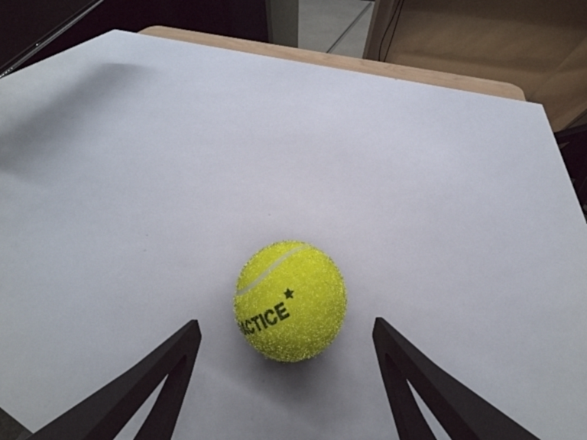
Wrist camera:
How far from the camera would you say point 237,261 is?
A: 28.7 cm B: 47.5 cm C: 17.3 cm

C: 17.3 cm

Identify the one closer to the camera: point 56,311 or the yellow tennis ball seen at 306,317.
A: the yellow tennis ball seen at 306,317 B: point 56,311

A: the yellow tennis ball seen at 306,317

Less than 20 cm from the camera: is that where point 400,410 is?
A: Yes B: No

A: Yes

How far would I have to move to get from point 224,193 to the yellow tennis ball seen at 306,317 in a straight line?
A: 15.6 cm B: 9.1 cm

A: 15.6 cm

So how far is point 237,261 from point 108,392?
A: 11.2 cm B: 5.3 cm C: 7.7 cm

A: 11.2 cm

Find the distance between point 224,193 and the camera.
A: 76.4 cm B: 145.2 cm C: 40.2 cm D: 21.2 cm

D: 21.2 cm

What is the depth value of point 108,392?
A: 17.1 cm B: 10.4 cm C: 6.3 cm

C: 6.3 cm

